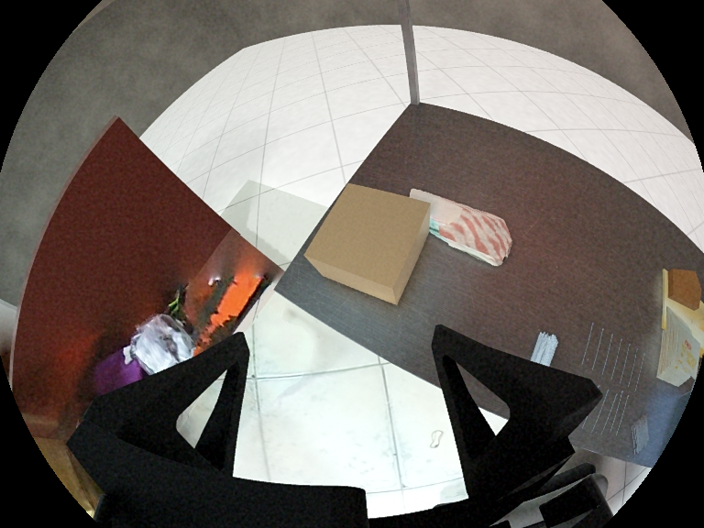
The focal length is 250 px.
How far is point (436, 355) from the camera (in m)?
0.107
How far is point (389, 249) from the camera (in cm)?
48.6
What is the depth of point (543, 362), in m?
0.403
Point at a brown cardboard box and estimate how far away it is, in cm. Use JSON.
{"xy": [396, 228], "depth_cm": 50.1}
